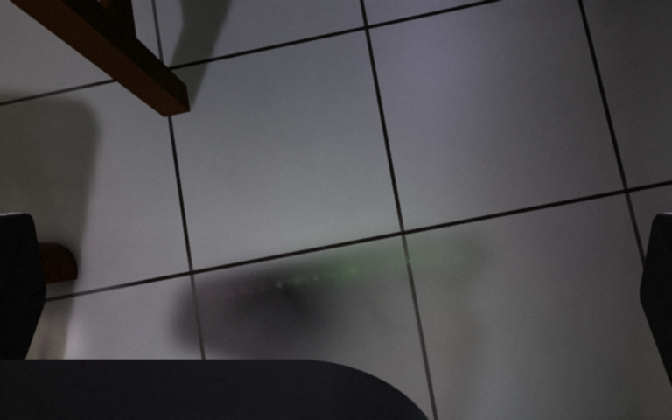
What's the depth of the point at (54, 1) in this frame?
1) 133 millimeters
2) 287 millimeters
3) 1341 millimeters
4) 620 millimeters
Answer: 4) 620 millimeters
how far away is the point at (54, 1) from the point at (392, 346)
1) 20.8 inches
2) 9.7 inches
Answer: 1) 20.8 inches
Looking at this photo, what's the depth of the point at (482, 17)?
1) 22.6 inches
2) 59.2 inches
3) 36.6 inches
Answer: 3) 36.6 inches
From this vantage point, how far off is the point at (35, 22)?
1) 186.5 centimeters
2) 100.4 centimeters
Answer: 2) 100.4 centimeters
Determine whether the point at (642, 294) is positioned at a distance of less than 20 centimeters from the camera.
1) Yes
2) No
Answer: 1) Yes
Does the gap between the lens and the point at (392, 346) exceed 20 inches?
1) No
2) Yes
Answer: 2) Yes
